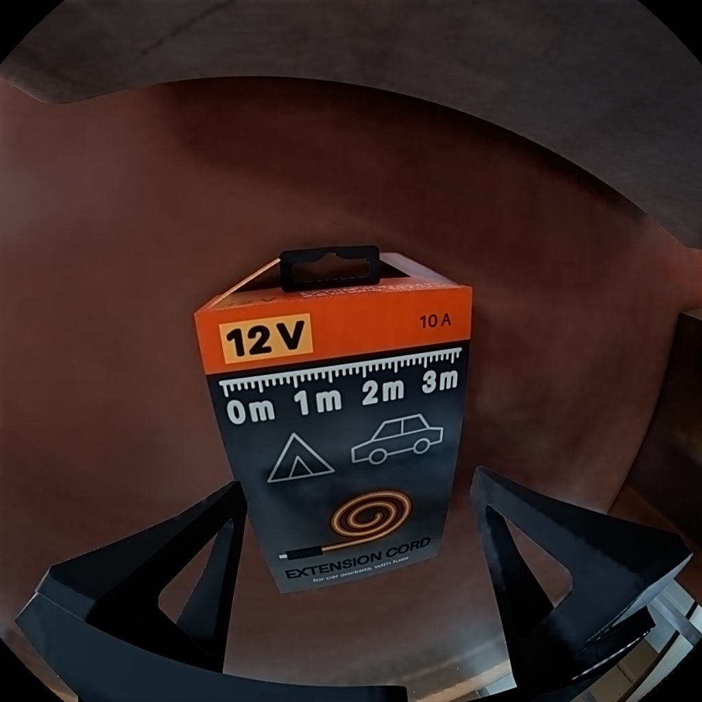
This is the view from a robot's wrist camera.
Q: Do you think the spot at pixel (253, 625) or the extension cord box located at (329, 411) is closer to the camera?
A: The extension cord box located at (329, 411) sits closer.
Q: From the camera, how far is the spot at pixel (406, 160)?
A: The spot at pixel (406, 160) sits about 0.142 m away.
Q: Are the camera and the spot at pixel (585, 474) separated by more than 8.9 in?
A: yep
